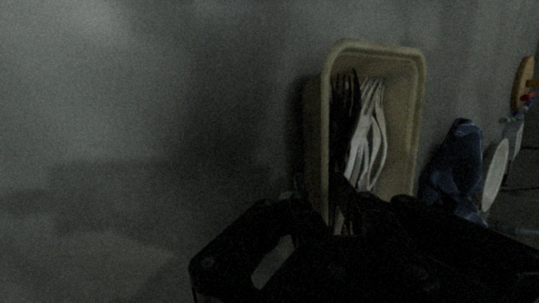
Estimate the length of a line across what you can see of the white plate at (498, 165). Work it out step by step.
Physical span ≈ 19.7 cm
Edge pixels: (482, 210), (499, 143)
Apparent span = sqrt((499 - 482)^2 + (210 - 143)^2) = 69 px
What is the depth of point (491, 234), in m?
0.085
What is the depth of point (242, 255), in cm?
8.1
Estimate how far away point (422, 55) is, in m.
0.194
